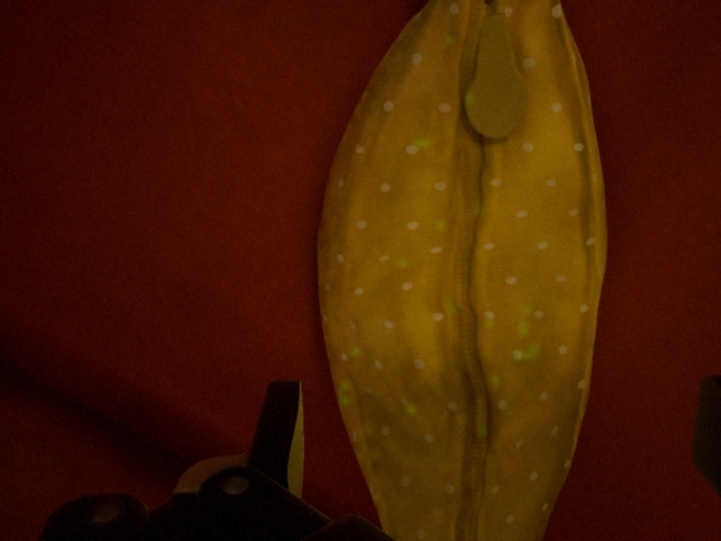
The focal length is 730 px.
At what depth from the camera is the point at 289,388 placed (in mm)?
149

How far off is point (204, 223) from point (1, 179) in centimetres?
6.7

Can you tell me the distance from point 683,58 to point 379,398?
133mm

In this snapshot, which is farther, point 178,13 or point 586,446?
point 586,446

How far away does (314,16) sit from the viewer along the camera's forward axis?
211 millimetres

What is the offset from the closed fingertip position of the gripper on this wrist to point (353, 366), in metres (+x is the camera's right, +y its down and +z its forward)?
(-0.032, 0.000, 0.040)

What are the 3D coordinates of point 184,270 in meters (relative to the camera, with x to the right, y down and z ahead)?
(-0.060, 0.000, 0.249)

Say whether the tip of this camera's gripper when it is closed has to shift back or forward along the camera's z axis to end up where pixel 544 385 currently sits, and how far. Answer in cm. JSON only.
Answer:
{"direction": "forward", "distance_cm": 3.1}

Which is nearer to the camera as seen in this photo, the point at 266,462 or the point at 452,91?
the point at 266,462

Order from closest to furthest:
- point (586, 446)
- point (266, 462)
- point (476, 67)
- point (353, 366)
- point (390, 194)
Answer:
point (266, 462) < point (476, 67) < point (390, 194) < point (353, 366) < point (586, 446)

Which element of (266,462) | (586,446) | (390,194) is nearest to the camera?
(266,462)

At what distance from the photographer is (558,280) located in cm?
19.7

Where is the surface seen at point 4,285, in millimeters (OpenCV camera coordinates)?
(-128, 6, 263)

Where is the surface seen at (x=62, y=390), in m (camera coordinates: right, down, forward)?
(-0.118, 0.048, 0.290)

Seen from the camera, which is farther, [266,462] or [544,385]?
[544,385]

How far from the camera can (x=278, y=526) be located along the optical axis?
0.10 metres

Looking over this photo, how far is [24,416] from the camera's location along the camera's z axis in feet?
0.88

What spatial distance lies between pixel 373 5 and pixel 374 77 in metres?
0.04

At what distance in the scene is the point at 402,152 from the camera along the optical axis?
0.18m

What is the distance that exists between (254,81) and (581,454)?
0.18m

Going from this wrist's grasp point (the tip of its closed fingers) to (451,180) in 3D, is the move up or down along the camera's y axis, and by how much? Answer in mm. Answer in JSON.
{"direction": "up", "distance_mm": 51}

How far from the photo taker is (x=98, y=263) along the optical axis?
0.822ft

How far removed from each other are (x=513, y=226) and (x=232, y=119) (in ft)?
0.31

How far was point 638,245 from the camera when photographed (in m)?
0.24

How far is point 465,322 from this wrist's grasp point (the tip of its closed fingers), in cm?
3.1

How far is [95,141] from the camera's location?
231 millimetres

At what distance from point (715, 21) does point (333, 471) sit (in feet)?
0.68
